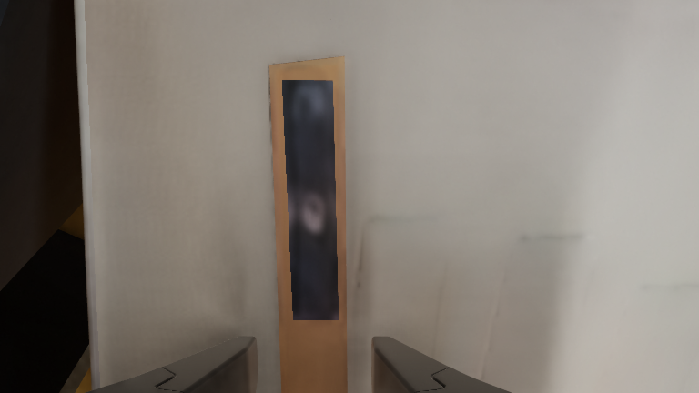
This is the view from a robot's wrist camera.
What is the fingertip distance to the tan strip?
I estimate 0.039 metres.
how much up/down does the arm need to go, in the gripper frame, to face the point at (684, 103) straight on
Estimate: 0.054 metres up.
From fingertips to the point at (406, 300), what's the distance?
About 0.024 metres from the point at (406, 300).
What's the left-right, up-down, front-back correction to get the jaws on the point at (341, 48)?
You'd move 0.006 metres right, 0.066 metres up and 0.010 metres forward.
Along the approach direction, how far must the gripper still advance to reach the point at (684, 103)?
0.009 metres ahead.
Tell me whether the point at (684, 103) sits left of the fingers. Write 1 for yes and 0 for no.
0
